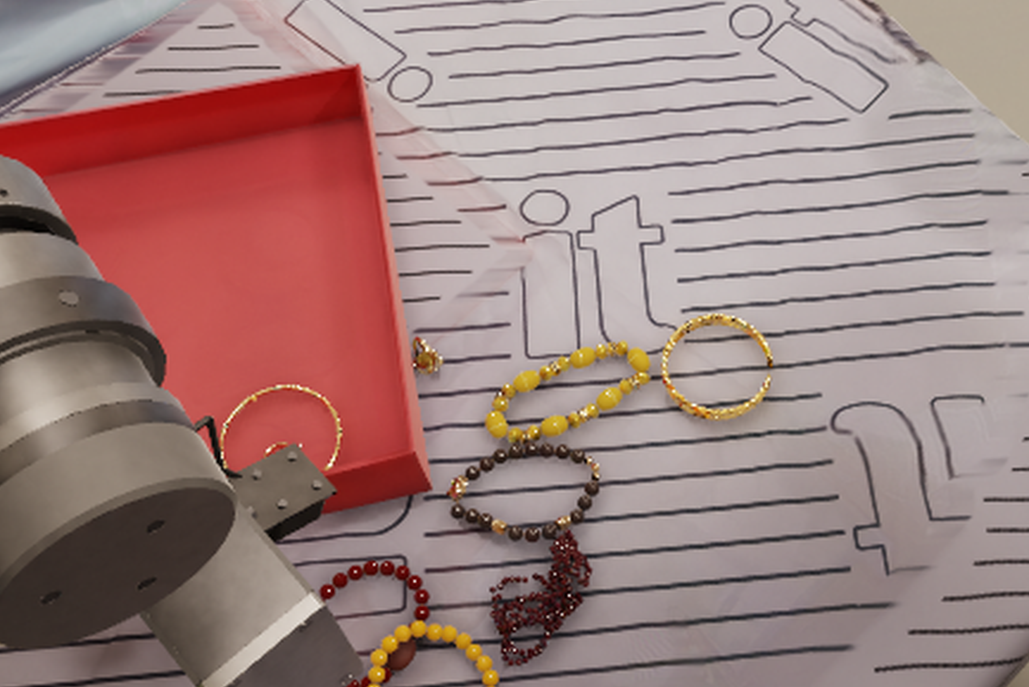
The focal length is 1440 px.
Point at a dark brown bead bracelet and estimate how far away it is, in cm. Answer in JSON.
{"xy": [519, 533], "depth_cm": 70.4}
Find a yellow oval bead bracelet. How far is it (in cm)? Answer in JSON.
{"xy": [585, 357], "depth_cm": 75.7}
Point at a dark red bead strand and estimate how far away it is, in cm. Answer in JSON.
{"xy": [564, 543], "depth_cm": 70.0}
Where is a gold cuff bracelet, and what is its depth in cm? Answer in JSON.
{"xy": [673, 393], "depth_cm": 74.4}
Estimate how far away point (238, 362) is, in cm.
75.7
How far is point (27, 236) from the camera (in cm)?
32.0
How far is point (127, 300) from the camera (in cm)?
32.6
